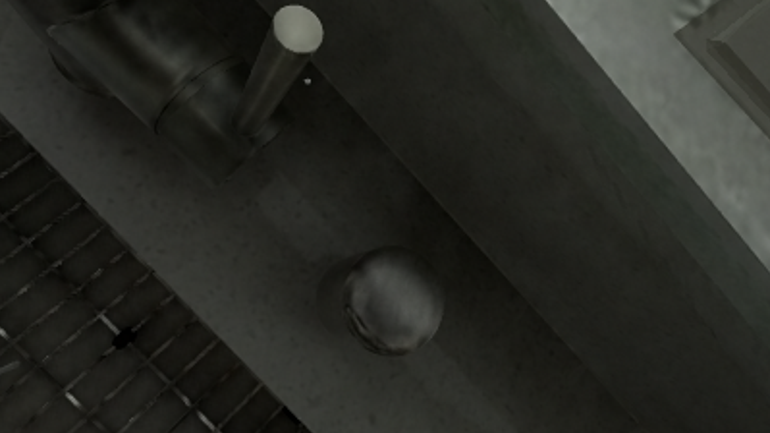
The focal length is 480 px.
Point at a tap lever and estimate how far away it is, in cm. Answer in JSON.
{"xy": [255, 97], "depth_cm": 12.6}
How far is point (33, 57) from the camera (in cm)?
21.5
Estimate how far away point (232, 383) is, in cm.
42.5
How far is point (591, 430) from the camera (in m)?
0.27
